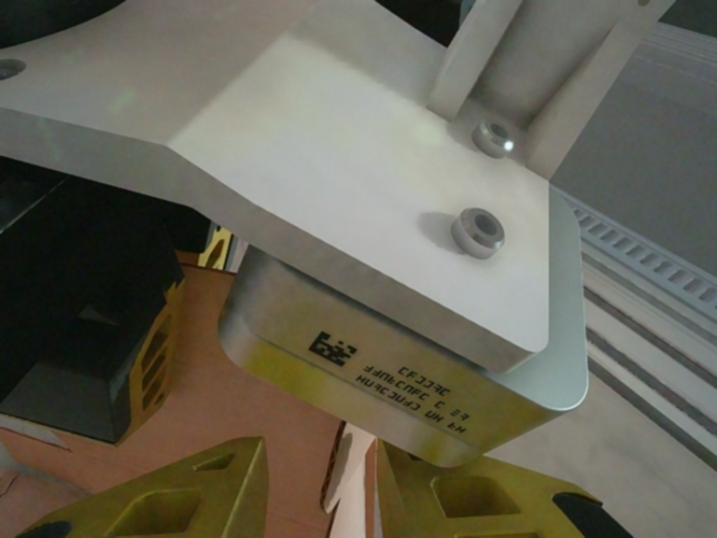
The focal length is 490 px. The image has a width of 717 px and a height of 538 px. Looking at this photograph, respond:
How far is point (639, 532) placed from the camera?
231 millimetres

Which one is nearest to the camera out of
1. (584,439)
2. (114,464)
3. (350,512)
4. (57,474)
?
(350,512)

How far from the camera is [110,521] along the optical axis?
2.48 inches

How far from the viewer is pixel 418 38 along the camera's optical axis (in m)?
0.077

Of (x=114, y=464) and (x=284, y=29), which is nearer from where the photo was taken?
(x=284, y=29)

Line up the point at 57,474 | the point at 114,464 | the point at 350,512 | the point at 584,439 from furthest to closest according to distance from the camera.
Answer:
the point at 584,439
the point at 57,474
the point at 114,464
the point at 350,512

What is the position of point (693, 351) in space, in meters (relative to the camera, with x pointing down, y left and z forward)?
(0.051, -0.207, 0.306)

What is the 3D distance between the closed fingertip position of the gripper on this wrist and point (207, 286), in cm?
4.1

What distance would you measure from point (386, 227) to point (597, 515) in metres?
0.046

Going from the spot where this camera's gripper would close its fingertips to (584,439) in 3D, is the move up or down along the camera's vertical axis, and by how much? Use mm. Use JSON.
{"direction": "down", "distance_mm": 55}

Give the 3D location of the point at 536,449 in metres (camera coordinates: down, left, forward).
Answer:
(0.096, -0.094, 0.261)

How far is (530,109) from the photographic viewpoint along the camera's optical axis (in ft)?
0.237

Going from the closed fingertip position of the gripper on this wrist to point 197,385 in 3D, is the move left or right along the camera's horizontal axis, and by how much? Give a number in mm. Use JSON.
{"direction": "left", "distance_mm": 37}

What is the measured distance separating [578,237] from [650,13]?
0.099 feet

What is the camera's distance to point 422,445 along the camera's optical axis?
0.211ft

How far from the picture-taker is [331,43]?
6.4 cm

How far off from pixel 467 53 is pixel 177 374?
0.111 meters

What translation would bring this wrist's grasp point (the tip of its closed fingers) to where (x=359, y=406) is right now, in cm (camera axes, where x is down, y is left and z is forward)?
(-1.9, -0.7, -3.4)

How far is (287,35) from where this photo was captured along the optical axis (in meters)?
0.061

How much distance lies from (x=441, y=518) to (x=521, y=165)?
4.7cm

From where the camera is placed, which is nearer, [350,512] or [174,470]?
[174,470]

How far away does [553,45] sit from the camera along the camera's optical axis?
0.216ft

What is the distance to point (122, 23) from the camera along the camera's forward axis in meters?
0.063

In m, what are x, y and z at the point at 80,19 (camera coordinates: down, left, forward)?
(-0.032, 0.036, 0.064)

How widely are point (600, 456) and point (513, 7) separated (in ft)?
0.851

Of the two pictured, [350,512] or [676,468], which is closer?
[350,512]
